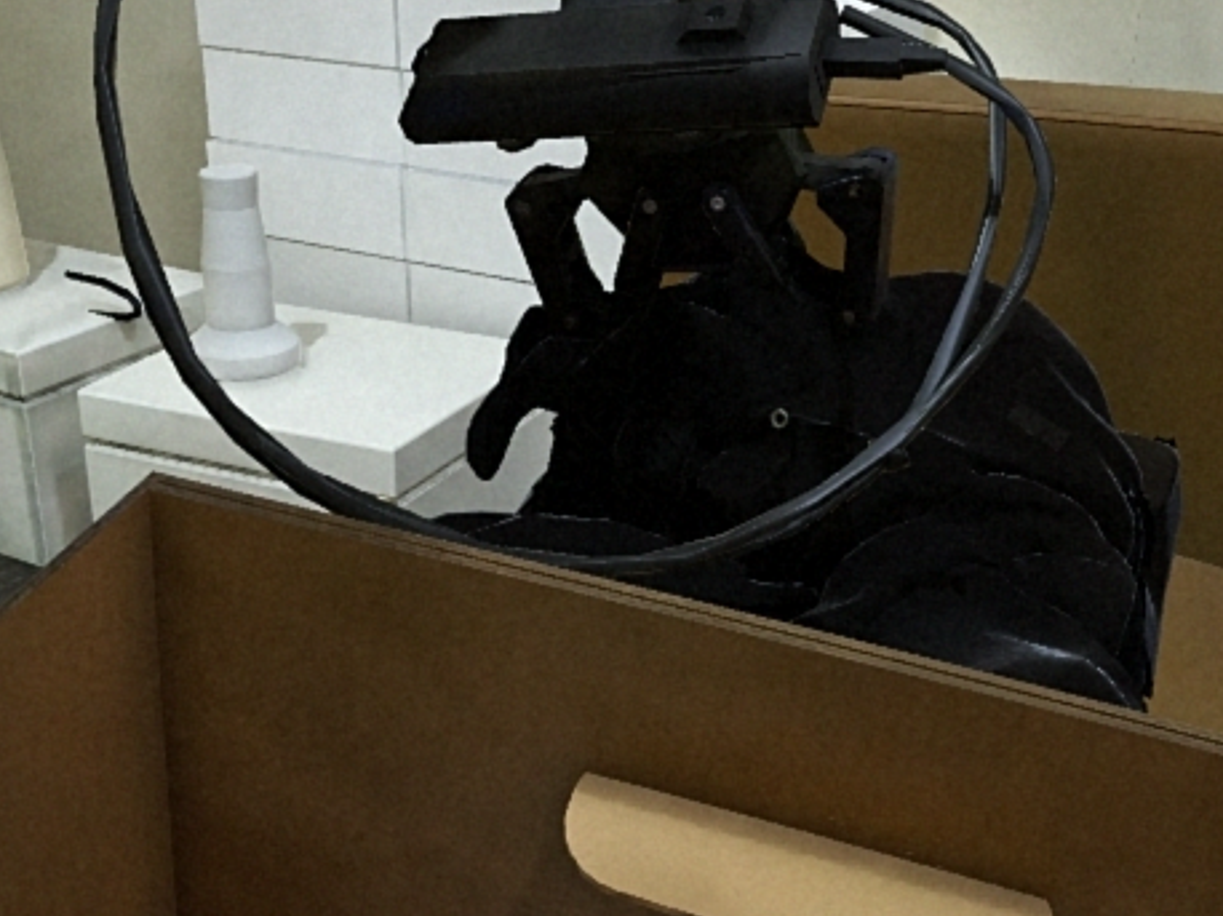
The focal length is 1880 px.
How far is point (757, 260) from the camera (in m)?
0.66
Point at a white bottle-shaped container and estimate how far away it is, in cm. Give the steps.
Location: (238, 257)
Opposite edges: (202, 168), (255, 379)
Apparent size = sqrt((255 - 202)^2 + (379 - 168)^2) = 218 px
Actual size ≈ 21.5 cm
Depth = focal length * actual size / apparent size = 1880 * 21.5 / 218 = 185.4 cm
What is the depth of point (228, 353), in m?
1.92
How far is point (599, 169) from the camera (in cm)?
66.6
